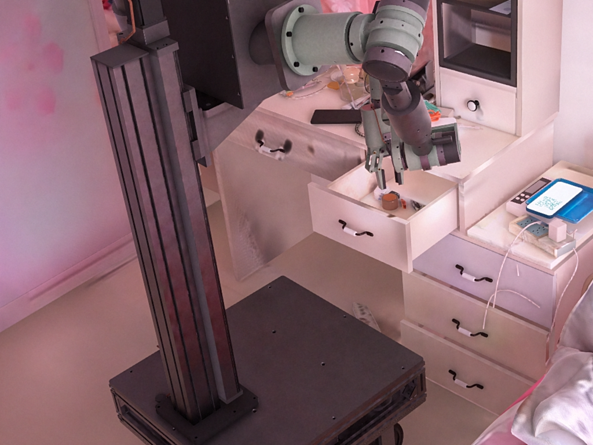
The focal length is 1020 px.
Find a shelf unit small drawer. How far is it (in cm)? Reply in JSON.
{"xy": [486, 98], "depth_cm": 258.9}
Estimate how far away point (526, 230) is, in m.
2.439
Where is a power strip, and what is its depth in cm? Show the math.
Pixel: (553, 238)
Edge pixels: (542, 250), (559, 220)
Size in the image = √((559 - 542)² + (250 - 220)²) = 34 px
Real size ≈ 8.1 cm
Depth = focal length × real size / size in the image = 1020 × 8.1 / 34 = 243.0 cm
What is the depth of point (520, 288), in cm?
247.4
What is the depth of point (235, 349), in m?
2.577
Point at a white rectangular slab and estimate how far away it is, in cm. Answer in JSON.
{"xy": [562, 192], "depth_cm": 251.9}
